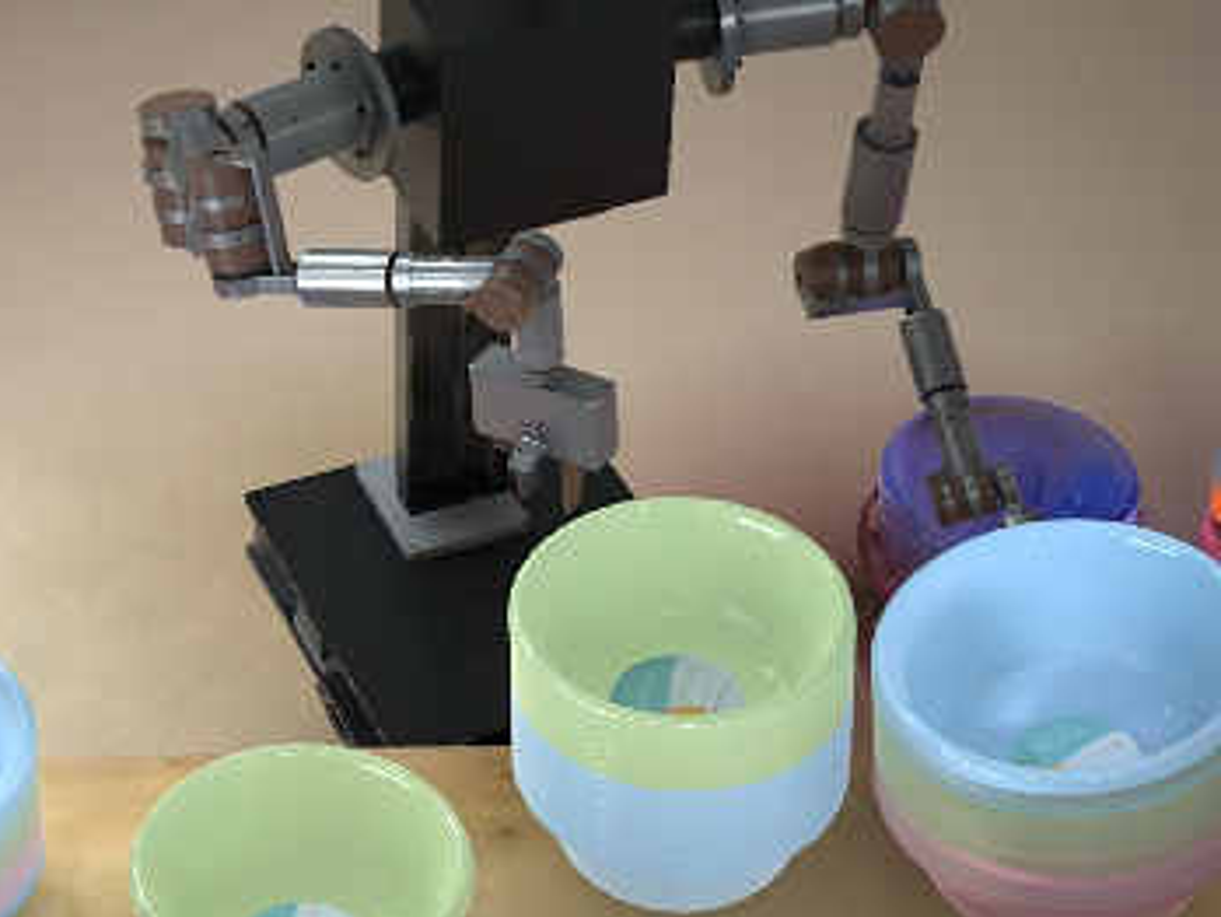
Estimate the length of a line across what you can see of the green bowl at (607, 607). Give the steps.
Physical size ≈ 34.6 cm
Opposite edges: (507, 617), (853, 617)
Apparent size = 853 − 507 = 346 px
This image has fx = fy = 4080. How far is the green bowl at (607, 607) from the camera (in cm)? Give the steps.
Distance from the camera = focal length × physical size / apparent size = 4080 × 34.6 / 346 = 408.0 cm
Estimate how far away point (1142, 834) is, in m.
3.970
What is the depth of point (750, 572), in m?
4.227
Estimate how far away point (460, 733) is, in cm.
494.3
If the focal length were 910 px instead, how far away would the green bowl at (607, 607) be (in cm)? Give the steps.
Distance from the camera = focal length × physical size / apparent size = 910 × 34.6 / 346 = 91.0 cm
